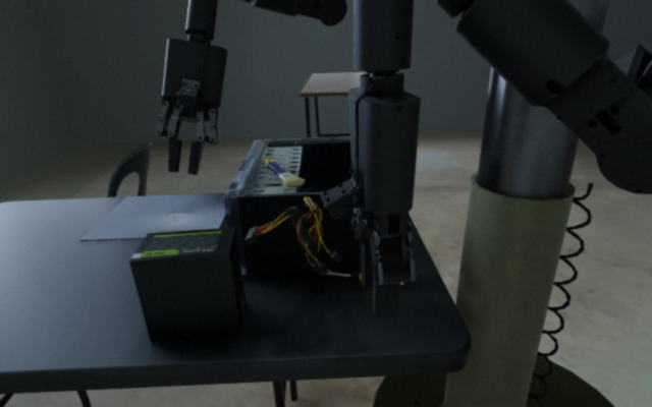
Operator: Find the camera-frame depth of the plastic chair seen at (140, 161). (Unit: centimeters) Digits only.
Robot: 160.6
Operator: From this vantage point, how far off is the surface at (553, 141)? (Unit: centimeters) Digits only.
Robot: 57.7
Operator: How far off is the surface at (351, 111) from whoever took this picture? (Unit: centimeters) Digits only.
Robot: 37.0
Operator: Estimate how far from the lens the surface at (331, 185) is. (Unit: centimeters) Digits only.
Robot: 120.1
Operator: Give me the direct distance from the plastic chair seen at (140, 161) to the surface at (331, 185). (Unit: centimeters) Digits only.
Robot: 86.0
